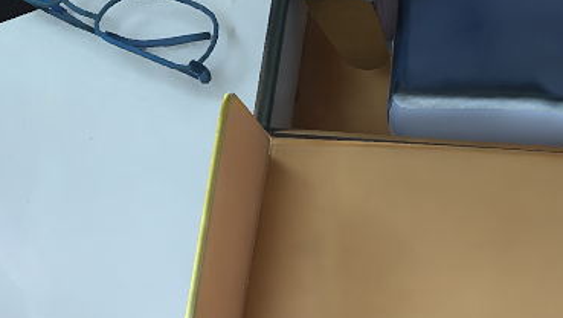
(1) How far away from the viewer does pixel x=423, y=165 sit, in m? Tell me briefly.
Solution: From the lens, pixel x=423, y=165 is about 1.22 m away.
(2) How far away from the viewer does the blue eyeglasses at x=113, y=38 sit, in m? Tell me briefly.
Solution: From the lens, the blue eyeglasses at x=113, y=38 is about 1.35 m away.
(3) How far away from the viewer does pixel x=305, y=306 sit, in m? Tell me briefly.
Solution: From the lens, pixel x=305, y=306 is about 1.18 m away.
